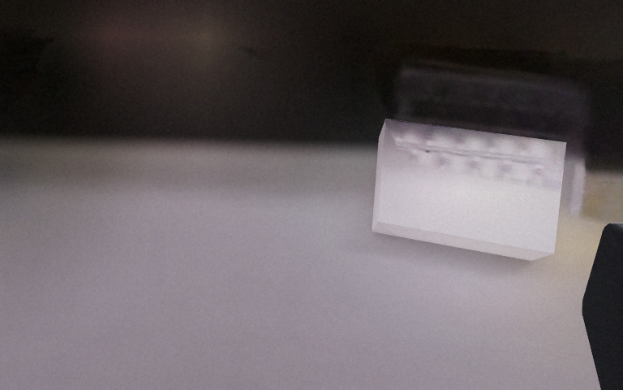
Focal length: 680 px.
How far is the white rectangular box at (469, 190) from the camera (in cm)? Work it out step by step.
Physical size ~ 25.6 cm
Edges: (375, 178), (559, 202)
Size in pixels = sqrt((559 - 375)**2 + (202 - 178)**2) = 186 px
Distance from the camera = focal length * physical size / size in pixels = 680 * 25.6 / 186 = 93.6 cm
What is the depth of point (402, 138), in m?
0.959
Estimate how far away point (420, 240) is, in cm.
102.6
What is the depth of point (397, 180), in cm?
94.7
